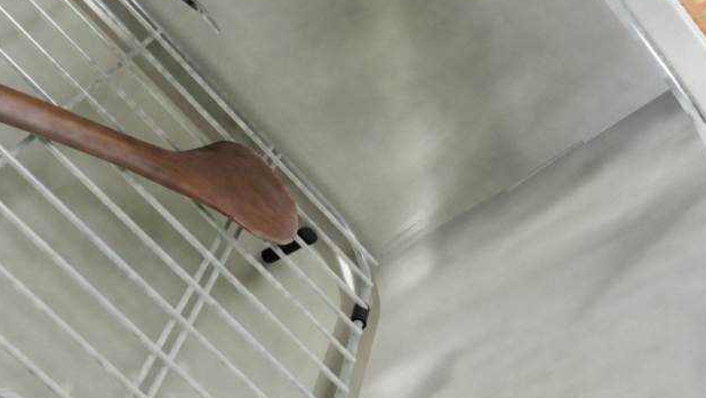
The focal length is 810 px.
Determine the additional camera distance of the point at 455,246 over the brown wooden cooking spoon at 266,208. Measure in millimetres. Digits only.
75
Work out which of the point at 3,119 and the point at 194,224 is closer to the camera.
point at 3,119
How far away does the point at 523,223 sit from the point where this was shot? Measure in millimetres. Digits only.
473
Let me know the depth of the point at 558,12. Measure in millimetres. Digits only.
466
